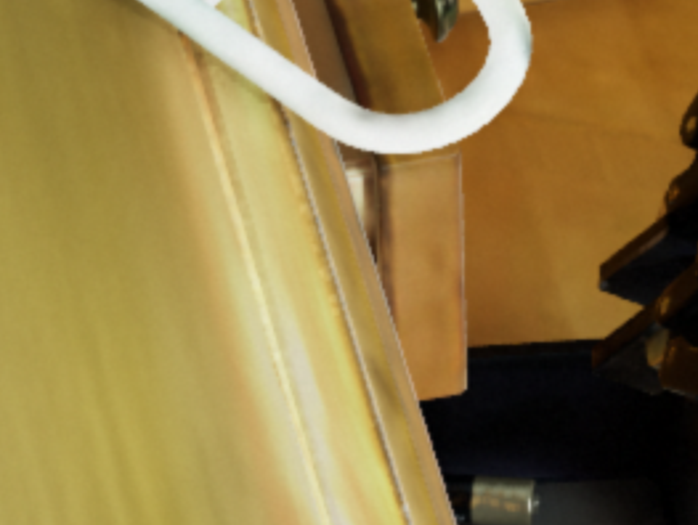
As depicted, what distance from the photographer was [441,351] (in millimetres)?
1256

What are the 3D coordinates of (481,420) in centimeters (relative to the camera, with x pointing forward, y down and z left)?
(143.7, 4.4, -3.7)

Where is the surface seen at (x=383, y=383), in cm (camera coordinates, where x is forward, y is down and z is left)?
(98.1, 2.3, -0.7)

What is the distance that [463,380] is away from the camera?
1.265 m

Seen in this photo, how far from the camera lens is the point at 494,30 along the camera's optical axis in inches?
37.56

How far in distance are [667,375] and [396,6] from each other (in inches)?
5.12

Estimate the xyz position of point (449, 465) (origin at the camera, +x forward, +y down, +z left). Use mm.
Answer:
(1448, 57, -28)

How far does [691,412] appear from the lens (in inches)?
55.83

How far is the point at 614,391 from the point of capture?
143.2cm

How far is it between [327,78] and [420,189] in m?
0.067

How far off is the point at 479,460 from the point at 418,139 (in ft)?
1.676

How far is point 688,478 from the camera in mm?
1420

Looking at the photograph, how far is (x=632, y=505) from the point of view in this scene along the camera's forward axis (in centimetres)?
144.3

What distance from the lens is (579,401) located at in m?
1.434

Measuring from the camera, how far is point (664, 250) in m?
1.356

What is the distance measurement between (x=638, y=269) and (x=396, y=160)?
17.0 cm
